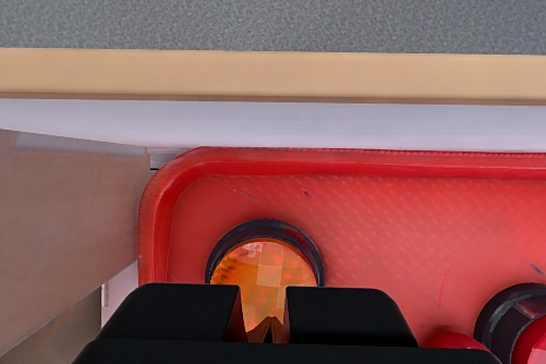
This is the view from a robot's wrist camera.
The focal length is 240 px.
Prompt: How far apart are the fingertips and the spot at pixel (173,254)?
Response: Approx. 9.2 centimeters.

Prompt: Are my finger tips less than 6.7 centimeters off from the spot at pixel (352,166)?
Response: No.

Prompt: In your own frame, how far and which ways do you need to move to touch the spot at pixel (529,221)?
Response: Right: 19.7 centimeters, up: 3.3 centimeters, forward: 5.8 centimeters.

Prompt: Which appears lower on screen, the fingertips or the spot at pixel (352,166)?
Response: The fingertips.

